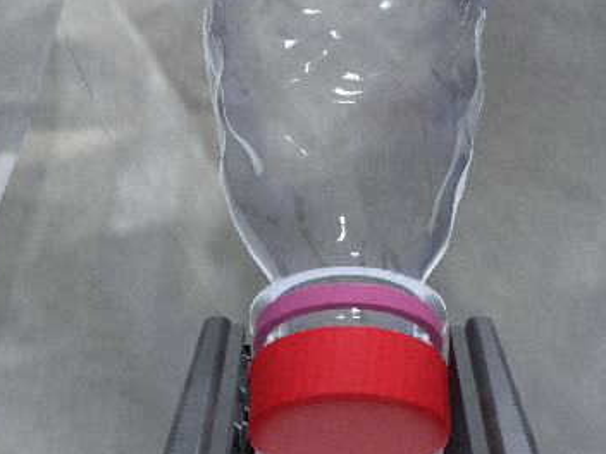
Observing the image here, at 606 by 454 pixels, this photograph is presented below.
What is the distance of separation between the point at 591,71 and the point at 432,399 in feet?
0.372

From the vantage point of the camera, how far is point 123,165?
0.226m

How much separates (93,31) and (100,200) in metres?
0.047

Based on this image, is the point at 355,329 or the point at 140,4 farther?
the point at 140,4

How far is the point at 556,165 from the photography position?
8.85 inches

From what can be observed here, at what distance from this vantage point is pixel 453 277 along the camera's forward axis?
8.31 inches

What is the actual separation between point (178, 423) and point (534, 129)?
122 mm

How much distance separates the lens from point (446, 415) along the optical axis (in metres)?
0.156

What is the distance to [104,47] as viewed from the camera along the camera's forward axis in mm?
244

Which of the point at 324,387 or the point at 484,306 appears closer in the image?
the point at 324,387

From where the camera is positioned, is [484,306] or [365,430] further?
[484,306]

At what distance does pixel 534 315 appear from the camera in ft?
0.677

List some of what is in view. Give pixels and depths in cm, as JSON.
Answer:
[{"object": "red plastic bottle cap", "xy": [391, 411], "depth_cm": 15.1}]

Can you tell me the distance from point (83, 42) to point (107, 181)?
0.130ft

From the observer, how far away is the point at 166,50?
0.243m

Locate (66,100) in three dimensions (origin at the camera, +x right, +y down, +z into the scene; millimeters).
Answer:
(-51, -27, 234)

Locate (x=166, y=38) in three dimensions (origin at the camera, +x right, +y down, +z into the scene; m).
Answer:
(-0.031, -0.043, 0.245)

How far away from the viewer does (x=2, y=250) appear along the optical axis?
212 mm
